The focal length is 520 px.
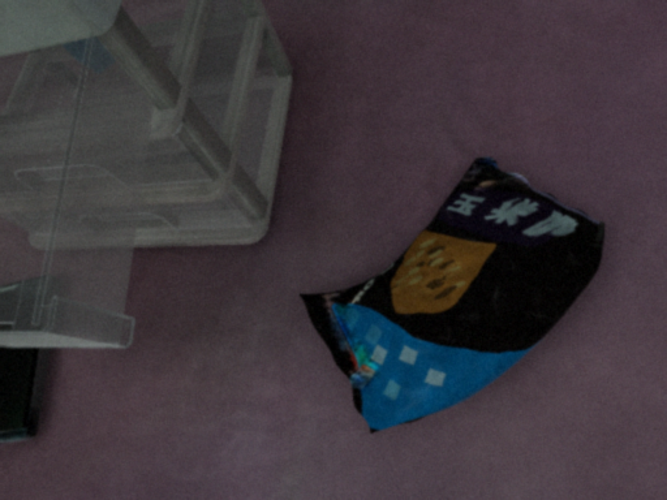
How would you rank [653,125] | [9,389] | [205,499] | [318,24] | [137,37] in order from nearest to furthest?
[137,37] → [205,499] → [653,125] → [9,389] → [318,24]

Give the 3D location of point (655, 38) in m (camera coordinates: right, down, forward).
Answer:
(0.225, -0.148, 0.365)

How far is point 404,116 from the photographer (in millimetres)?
395

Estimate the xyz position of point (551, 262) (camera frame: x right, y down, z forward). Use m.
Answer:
(0.122, 0.007, 0.293)

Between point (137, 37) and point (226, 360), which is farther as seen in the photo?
point (226, 360)

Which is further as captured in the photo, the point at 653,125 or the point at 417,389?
the point at 653,125

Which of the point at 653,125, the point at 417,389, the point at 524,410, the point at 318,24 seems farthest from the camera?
the point at 318,24

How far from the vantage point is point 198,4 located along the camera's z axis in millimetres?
306

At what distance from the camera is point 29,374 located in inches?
14.64

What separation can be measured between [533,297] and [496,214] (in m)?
0.056

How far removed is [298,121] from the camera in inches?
16.55

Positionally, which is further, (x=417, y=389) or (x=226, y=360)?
(x=226, y=360)

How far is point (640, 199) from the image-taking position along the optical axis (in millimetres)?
321

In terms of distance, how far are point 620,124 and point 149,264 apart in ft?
1.145

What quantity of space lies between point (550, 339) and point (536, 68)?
0.202m

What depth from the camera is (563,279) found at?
0.288 meters

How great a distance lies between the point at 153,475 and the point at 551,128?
0.349 meters

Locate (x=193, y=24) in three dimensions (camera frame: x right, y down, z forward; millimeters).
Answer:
(-80, -130, 300)

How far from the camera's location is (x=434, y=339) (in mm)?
275

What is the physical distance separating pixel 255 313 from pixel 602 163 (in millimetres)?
249

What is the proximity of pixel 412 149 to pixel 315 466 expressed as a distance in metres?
0.225

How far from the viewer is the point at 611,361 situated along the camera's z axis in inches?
11.36

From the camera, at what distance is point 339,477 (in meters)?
0.301
